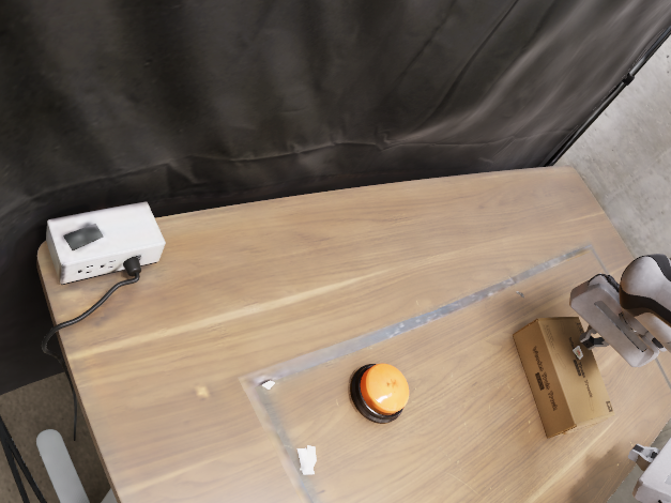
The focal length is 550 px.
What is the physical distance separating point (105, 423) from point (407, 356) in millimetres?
459

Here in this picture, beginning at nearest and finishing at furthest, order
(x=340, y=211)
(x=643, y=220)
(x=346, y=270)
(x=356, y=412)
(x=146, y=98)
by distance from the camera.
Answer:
(x=146, y=98), (x=356, y=412), (x=346, y=270), (x=340, y=211), (x=643, y=220)

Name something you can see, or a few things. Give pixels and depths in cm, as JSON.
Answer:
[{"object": "cardboard packing box", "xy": [543, 351], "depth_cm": 91.6}, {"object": "orange button", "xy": [389, 391], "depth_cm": 72.2}, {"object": "white power box", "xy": [93, 243], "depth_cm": 62.3}]

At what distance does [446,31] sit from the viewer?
72.7 cm

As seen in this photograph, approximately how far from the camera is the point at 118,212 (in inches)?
26.20

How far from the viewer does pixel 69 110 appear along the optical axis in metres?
0.51

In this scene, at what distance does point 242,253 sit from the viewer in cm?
78.6

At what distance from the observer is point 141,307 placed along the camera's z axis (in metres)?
0.66

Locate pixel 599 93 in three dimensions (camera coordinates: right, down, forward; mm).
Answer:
(692, -419, 1289)

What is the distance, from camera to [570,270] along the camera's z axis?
122.2 cm

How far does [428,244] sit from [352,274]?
20.3cm

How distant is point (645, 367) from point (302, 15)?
3.754 ft

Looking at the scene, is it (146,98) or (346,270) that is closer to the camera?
(146,98)

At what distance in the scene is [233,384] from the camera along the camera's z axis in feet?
2.18

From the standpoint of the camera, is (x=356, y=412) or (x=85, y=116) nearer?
(x=85, y=116)

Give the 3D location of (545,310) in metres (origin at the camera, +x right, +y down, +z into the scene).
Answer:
(0.436, 0.117, 1.079)

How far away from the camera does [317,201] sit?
92.1 cm

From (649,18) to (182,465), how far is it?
1257mm
